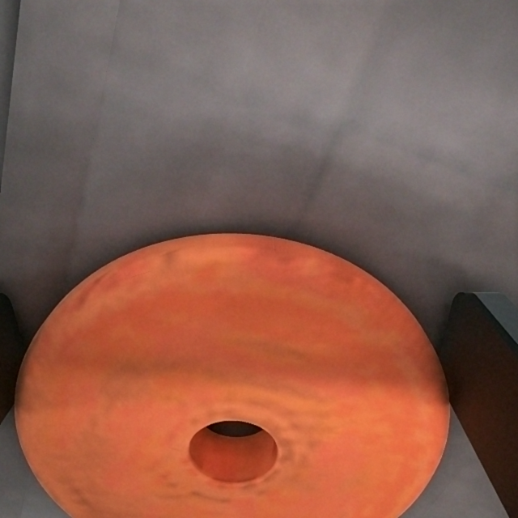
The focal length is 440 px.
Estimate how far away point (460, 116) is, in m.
0.071
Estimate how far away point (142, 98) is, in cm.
6.9
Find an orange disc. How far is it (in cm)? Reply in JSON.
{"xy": [190, 363], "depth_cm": 7.6}
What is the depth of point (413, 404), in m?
0.080
